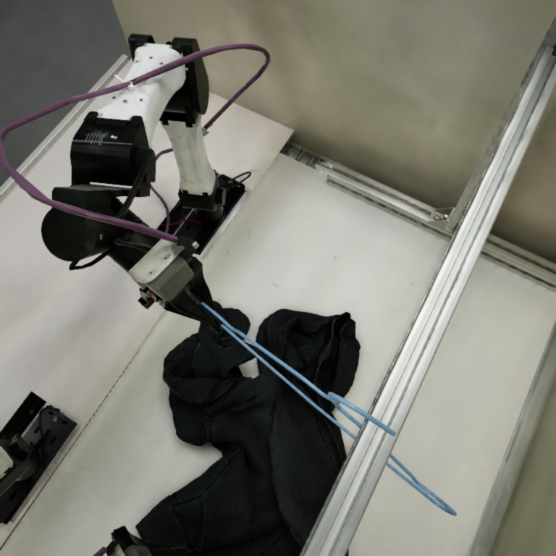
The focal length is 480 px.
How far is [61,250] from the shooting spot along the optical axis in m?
0.48

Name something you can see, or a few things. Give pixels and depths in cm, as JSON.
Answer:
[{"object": "light blue hanger", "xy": [371, 419], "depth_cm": 38.4}]

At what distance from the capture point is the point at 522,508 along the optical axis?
85.0 centimetres

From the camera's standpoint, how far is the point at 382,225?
1083 millimetres

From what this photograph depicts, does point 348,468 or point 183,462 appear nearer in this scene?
point 348,468

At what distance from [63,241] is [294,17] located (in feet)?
2.14

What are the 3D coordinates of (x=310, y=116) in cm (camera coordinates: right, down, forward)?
(7.5, -36.7, 109.9)

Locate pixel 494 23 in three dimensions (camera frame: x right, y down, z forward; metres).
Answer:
(0.318, -0.374, 0.708)

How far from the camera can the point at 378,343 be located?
981 mm

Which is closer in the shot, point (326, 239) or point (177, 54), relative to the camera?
point (177, 54)

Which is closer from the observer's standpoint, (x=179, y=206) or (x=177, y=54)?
(x=177, y=54)

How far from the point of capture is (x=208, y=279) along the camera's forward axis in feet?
3.41

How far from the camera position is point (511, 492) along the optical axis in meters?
0.88

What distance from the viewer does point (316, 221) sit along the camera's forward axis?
1.09 m

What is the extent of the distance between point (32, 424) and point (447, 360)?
81.2cm

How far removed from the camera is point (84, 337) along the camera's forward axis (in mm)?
985

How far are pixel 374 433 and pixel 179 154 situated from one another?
60.2 centimetres

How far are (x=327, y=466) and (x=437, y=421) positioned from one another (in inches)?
9.40
